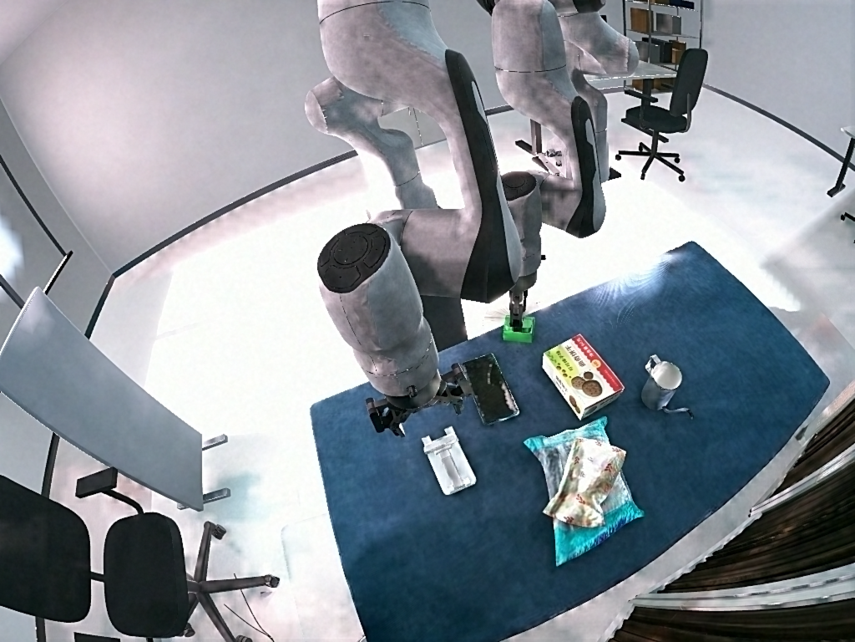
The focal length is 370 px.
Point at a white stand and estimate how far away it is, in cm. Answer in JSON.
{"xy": [452, 477], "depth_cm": 62.6}
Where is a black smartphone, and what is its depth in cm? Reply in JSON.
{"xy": [486, 373], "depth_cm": 77.8}
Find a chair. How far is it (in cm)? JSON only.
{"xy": [144, 542], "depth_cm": 87.7}
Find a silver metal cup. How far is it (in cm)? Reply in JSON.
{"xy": [666, 371], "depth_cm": 62.8}
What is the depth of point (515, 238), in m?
0.352
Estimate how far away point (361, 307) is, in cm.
29.9
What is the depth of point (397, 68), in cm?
26.5
